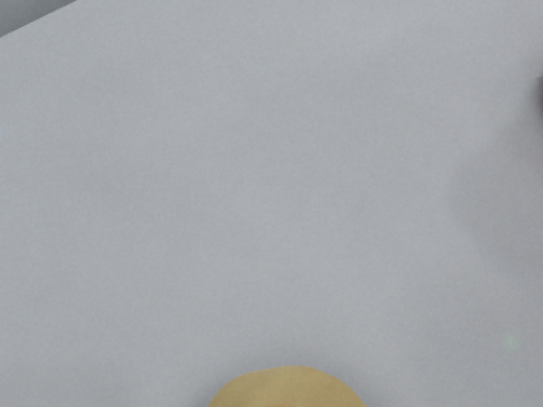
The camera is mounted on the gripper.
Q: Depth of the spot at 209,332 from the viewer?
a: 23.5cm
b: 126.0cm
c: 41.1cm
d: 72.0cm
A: a
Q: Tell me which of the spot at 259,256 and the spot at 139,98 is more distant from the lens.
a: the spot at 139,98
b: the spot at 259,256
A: a
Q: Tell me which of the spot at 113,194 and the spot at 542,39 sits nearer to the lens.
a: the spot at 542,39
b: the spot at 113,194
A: b
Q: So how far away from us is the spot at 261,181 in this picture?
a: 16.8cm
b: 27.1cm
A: b
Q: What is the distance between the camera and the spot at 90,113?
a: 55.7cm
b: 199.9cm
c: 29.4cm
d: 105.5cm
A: c
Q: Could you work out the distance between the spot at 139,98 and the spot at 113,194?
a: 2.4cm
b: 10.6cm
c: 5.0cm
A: c
